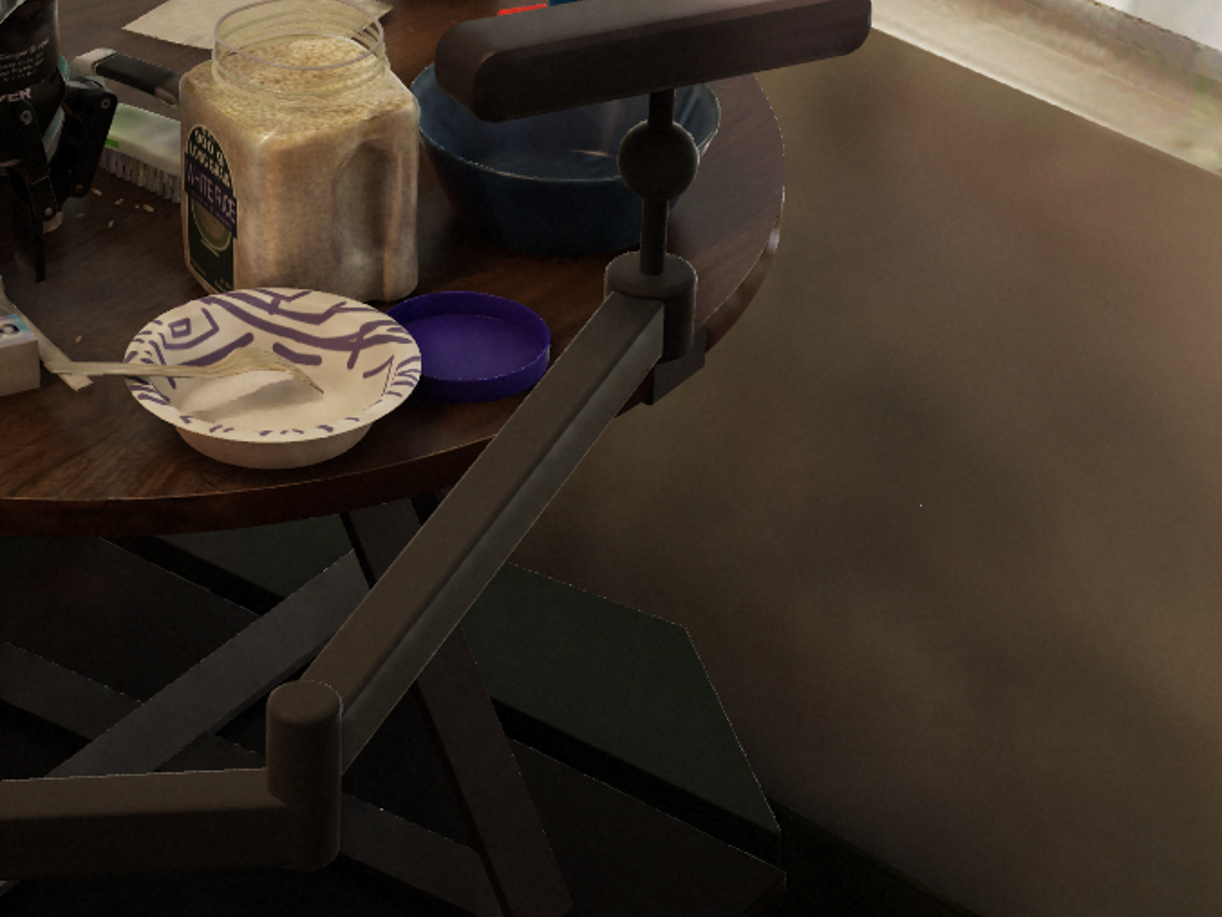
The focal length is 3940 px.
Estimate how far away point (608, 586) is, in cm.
335.9
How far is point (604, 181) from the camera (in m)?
2.117
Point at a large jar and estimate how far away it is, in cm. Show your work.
Position in the image: (306, 201)
Edges: (180, 148), (418, 148)
Span in the image = 418 - 180 = 238 px
Real span ≈ 12.6 cm
Depth = focal length · real span / span in the image = 3940 · 12.6 / 238 = 208.6 cm
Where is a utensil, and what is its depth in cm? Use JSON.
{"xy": [255, 360], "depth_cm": 199.4}
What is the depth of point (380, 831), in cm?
240.5
